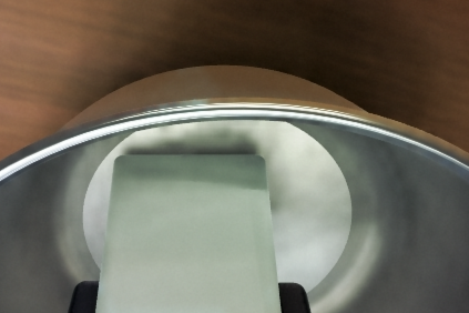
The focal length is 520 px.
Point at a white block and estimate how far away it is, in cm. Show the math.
Location: (216, 294)
Endpoints: (99, 280), (278, 280)
Apparent size = 278 - 99 = 179 px
Real size ≈ 3.0 cm
Distance from the camera = focal length · real size / apparent size = 520 · 3.0 / 179 = 8.7 cm
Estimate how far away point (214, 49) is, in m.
0.114
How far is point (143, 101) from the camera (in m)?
0.082
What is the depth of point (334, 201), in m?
0.131
